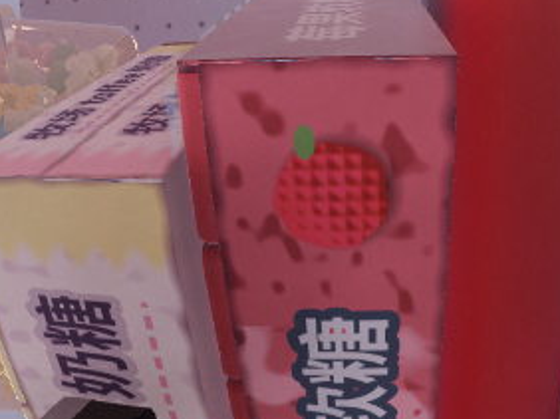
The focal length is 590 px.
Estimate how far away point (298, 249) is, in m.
0.088
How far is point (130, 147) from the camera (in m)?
0.089
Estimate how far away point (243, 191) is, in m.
0.084
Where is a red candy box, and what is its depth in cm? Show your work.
Pixel: (358, 247)
Edge pixels: (205, 283), (446, 283)
Size in pixels = 446 − 205 = 241 px
Real size ≈ 3.9 cm
Distance from the camera = focal length × real size / size in pixels = 590 × 3.9 / 241 = 9.5 cm
